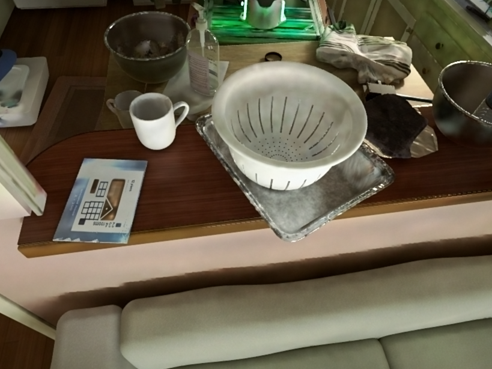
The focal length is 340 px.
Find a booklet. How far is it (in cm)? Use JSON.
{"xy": [105, 186], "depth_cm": 66.5}
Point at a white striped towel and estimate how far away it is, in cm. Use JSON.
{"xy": [379, 67], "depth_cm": 114.2}
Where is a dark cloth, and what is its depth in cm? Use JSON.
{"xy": [395, 137], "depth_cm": 75.8}
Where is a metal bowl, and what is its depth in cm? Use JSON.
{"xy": [131, 47], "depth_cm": 114.0}
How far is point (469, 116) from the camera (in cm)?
67.7
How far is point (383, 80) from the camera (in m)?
1.140
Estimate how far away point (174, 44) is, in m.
1.156
